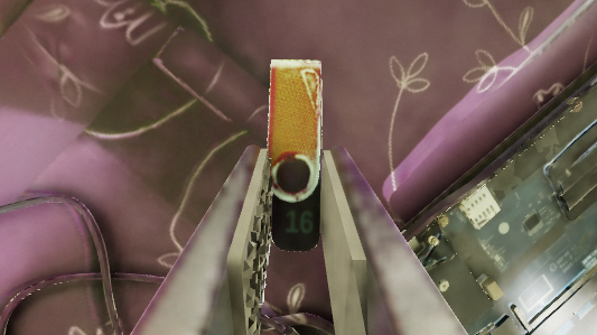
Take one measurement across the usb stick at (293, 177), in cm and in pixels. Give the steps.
True size ~ 6.0 cm
Endpoints: (292, 250), (295, 59)
Size in the image = sqrt((295 - 292)**2 + (250 - 59)**2) = 191 px
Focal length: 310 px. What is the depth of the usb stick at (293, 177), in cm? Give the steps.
Depth = focal length * true size / size in the image = 310 * 6.0 / 191 = 9.7 cm
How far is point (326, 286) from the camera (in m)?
0.162
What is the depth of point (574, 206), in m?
0.164
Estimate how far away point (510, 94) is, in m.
0.167
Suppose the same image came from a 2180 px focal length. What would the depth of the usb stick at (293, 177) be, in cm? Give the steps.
Depth = focal length * true size / size in the image = 2180 * 6.0 / 191 = 68.5 cm
